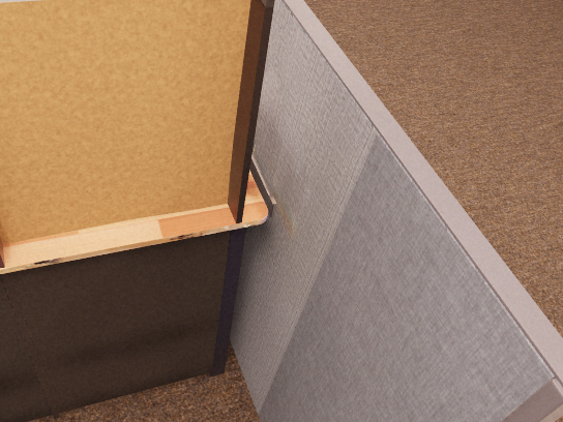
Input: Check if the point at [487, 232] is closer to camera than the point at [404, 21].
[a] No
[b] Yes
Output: b
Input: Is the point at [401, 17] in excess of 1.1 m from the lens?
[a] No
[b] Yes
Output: b
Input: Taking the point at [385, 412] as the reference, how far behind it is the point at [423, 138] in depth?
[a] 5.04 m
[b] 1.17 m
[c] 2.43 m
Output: b
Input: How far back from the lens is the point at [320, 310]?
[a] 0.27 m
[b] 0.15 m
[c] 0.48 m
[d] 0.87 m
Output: d
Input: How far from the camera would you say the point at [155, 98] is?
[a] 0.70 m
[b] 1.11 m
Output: a
